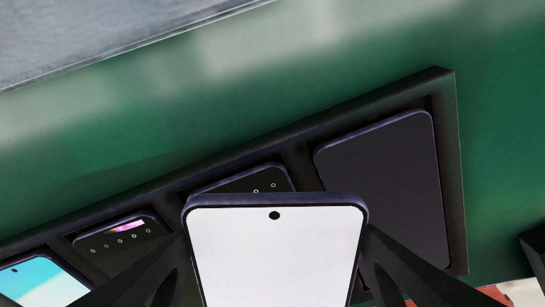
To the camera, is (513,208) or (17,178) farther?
(513,208)

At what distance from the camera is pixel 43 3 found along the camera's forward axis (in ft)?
0.43

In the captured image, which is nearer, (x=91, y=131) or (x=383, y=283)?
(x=383, y=283)

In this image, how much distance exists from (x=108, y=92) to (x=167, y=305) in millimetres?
137

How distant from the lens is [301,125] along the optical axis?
0.532ft

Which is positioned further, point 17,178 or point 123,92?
point 17,178

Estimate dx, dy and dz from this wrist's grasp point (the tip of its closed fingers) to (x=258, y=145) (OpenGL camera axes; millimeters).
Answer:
(-10, 42, -55)

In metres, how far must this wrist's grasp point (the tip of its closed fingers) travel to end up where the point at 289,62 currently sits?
0.10

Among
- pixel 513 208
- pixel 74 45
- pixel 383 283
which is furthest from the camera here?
pixel 513 208

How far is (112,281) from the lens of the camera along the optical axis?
0.225 feet

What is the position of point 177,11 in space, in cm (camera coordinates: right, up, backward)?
(-5.1, 7.7, -13.4)

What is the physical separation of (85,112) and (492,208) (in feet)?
1.08

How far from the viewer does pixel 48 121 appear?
0.553 feet

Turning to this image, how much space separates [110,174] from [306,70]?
0.538 feet

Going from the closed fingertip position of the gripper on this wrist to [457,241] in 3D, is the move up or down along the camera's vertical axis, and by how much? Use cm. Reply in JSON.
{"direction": "down", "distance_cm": 3.6}

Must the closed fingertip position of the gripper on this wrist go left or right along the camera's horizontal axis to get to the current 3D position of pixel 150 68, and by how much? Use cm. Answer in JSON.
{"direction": "left", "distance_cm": 7.7}

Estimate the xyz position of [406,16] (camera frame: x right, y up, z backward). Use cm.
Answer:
(7.8, 7.9, -14.4)

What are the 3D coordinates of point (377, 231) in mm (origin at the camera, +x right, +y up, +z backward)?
(41, -30, -96)

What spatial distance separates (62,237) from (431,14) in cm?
29.7

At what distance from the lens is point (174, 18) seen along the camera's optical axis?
13.5 centimetres

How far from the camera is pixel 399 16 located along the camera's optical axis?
14.4cm

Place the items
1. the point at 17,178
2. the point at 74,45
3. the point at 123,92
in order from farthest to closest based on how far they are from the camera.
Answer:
the point at 17,178 > the point at 123,92 > the point at 74,45

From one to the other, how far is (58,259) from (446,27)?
0.33m

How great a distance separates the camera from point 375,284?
0.311 feet

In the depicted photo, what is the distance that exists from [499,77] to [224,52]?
7.02 inches

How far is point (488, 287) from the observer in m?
1.20

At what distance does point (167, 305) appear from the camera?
89 millimetres
